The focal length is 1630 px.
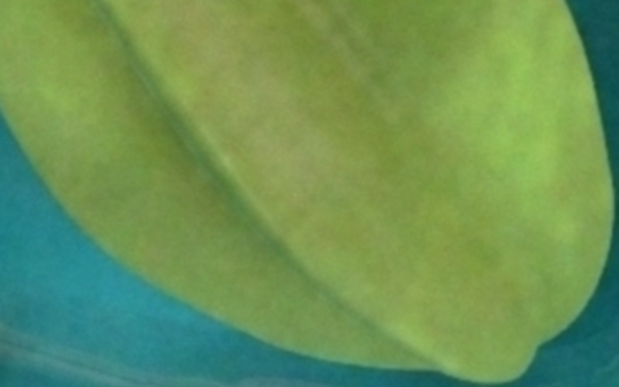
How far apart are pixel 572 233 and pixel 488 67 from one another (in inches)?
0.89

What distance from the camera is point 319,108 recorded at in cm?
13.0

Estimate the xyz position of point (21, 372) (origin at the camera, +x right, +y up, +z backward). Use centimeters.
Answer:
(-3.2, -2.0, -18.4)

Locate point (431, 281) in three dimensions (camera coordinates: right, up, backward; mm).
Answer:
(10, -8, -141)

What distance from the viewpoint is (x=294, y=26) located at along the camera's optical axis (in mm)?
130

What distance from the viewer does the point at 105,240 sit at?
151mm

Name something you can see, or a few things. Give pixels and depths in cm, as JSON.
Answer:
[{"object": "green toy food", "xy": [378, 108], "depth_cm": 13.6}]

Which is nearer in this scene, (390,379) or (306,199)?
(306,199)

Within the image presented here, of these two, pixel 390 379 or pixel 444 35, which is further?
pixel 390 379

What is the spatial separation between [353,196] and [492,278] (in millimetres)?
23

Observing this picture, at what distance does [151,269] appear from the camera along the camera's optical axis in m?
0.153

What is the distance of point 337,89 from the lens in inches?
5.21

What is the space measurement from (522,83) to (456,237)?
0.016m

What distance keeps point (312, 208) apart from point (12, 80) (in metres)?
0.030

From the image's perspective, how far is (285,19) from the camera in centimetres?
12.9

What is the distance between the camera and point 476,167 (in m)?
0.144

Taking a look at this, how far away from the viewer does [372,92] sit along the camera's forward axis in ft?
0.446

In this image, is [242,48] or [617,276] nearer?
[242,48]
